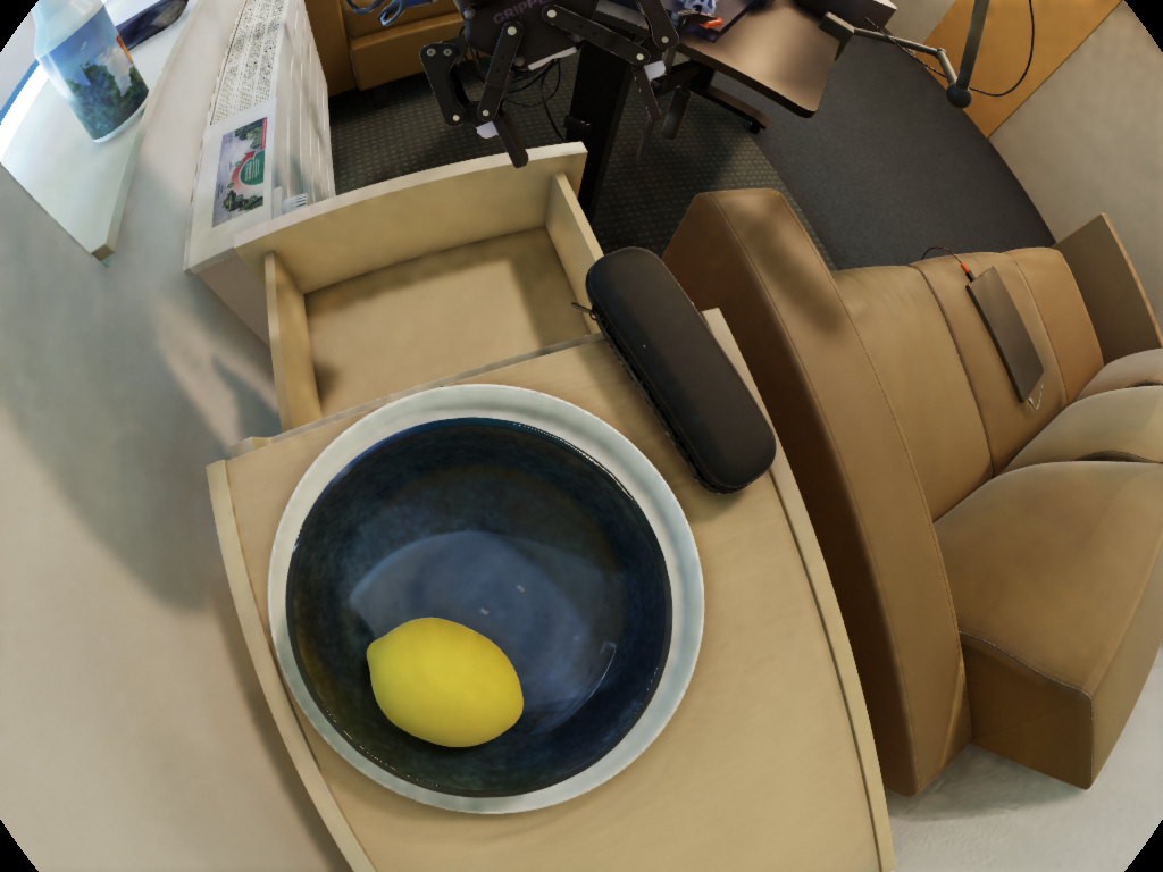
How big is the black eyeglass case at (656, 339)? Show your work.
Physical size ≈ 17.6 cm
Edge pixels: (599, 258), (756, 479)
Apparent size = √((756 − 599)² + (479 − 258)²) = 271 px
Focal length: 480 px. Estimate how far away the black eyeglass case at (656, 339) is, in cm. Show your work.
Depth = focal length × physical size / apparent size = 480 × 17.6 / 271 = 31.2 cm
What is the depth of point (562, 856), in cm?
23.4
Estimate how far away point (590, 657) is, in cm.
24.8
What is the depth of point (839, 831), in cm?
25.8
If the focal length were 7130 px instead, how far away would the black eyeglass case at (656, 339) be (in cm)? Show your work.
Depth = focal length × physical size / apparent size = 7130 × 17.6 / 271 = 463.1 cm
